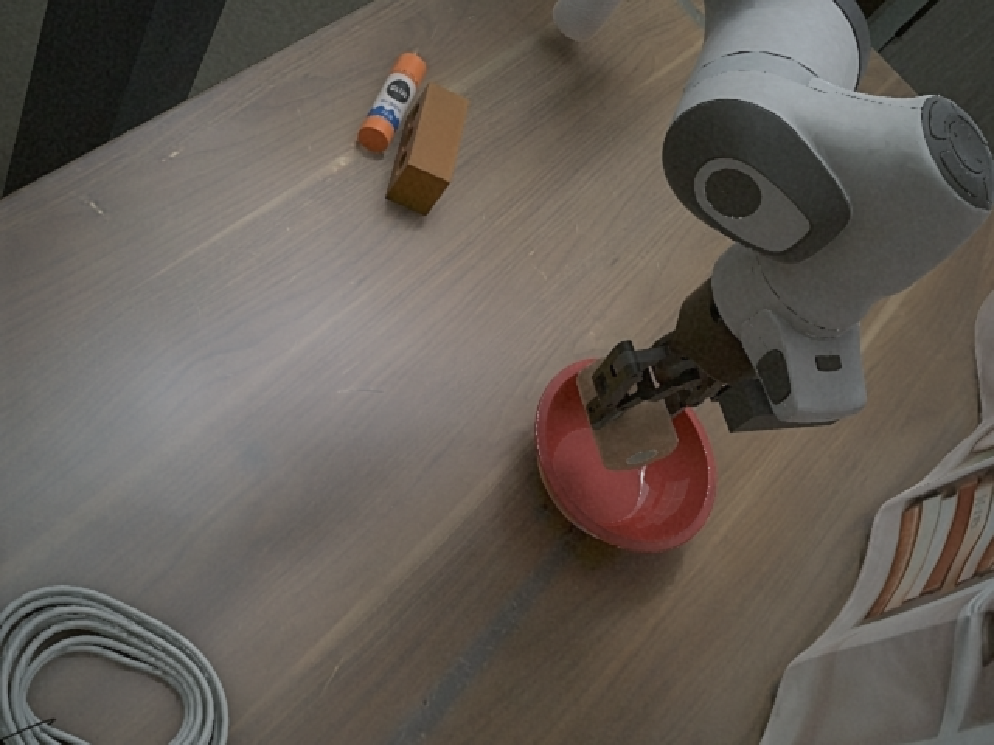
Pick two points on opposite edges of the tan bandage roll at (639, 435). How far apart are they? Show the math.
Physical size ≈ 5.8 cm
Endpoints: (599, 451), (672, 422)
Size in pixels = sqrt((672 - 599)^2 + (451 - 422)^2) = 79 px
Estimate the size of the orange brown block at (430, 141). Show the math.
Physical size ≈ 11.1 cm
Endpoints: (412, 210), (444, 88)
Size in pixels = sqrt((444 - 412)^2 + (210 - 88)^2) = 126 px
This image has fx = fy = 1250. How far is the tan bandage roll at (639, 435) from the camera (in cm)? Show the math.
Depth = focal length * physical size / size in pixels = 1250 * 5.8 / 79 = 91.8 cm
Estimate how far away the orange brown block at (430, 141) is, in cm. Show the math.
Depth = focal length * physical size / size in pixels = 1250 * 11.1 / 126 = 110.1 cm
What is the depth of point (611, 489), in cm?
102.6
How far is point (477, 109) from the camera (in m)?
1.160
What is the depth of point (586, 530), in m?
0.961
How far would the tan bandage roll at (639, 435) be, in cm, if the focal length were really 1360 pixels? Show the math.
Depth = focal length * physical size / size in pixels = 1360 * 5.8 / 79 = 99.8 cm
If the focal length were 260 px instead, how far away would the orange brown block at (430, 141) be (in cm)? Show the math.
Depth = focal length * physical size / size in pixels = 260 * 11.1 / 126 = 22.9 cm
